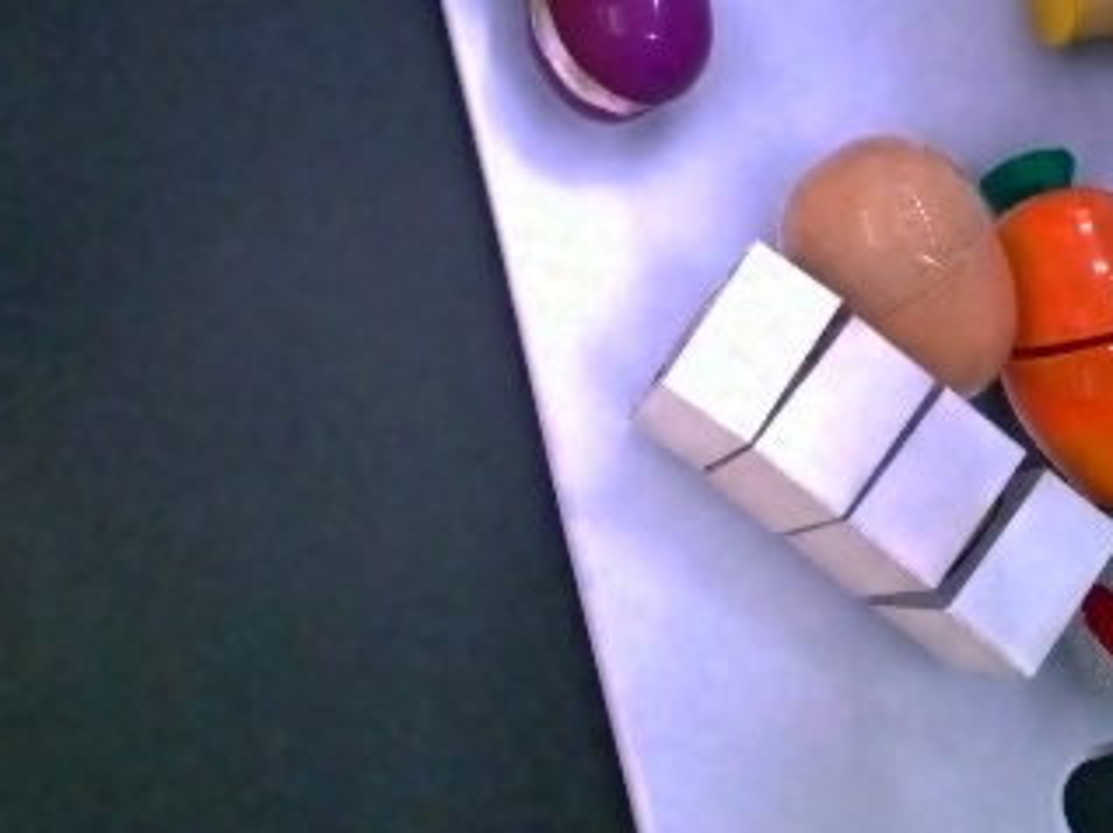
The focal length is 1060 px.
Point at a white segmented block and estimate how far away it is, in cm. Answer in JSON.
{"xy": [722, 372], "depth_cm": 20.5}
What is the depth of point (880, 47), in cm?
26.5
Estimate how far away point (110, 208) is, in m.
0.242
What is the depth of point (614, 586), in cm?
23.2
